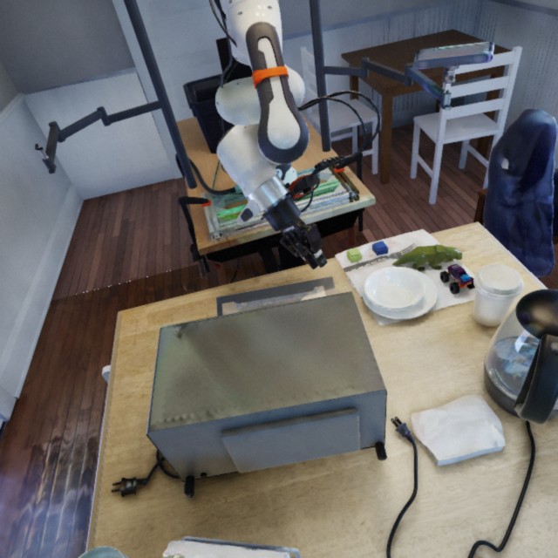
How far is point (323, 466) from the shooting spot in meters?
0.716

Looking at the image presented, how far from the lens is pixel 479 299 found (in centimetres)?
84.4

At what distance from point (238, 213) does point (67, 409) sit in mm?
1385

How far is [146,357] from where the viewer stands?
37.77 inches

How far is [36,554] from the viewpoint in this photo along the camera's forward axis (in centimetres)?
152.9

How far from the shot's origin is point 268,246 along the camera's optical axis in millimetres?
1399

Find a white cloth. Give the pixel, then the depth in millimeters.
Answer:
[467, 416], 727 millimeters

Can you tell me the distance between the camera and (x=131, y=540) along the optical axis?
675 mm

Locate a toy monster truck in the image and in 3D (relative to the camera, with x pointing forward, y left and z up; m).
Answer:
(464, 281), at (0.925, -0.422, -0.005)

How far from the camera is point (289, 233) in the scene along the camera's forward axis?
93.1 centimetres

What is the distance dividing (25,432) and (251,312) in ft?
5.875

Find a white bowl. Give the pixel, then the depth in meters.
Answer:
(395,286), 0.983 meters

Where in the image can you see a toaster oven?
(224, 403)

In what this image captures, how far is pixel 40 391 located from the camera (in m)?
2.097

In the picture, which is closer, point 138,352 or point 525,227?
point 138,352

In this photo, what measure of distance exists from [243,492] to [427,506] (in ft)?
0.995

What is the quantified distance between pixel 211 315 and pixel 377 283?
42.1 centimetres

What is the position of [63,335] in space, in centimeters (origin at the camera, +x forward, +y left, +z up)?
(237.4, 126.1, -32.9)

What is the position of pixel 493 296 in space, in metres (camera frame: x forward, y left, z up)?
(0.801, -0.424, -0.035)

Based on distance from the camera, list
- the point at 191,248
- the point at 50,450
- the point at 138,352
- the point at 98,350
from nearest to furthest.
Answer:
the point at 138,352, the point at 191,248, the point at 50,450, the point at 98,350

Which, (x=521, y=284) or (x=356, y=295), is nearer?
(x=521, y=284)
